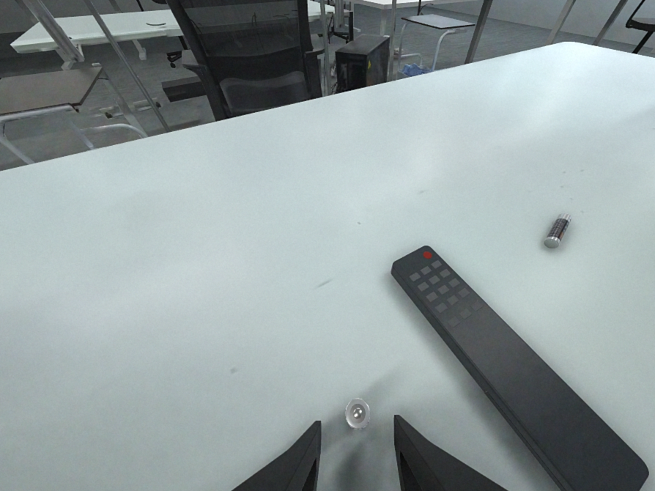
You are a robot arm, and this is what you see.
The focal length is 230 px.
### how should u move the fingers to reach the dark grey remote control near (517, 387) (side, height, depth)
Give it in millimetres.
87 to the right, 16 up, 8 forward

### the battery near (559, 231) less than 100 mm from the end effector fingertips
No

### Test item: indicate whether the spot at (78, 328) is located left or right of the gripper.
left

### What's the distance from the claw tips to the spot at (50, 220) (millimetres)? Just the number.
336

### Report the horizontal and vertical correction that brings the gripper in line with the spot at (470, 325). Give it in millimetres.
72 to the right, 43 up

### Please estimate how far the spot at (470, 325) lies ahead of the gripper tips along its pointing axis. Give it in millimetres. Just the number.
28

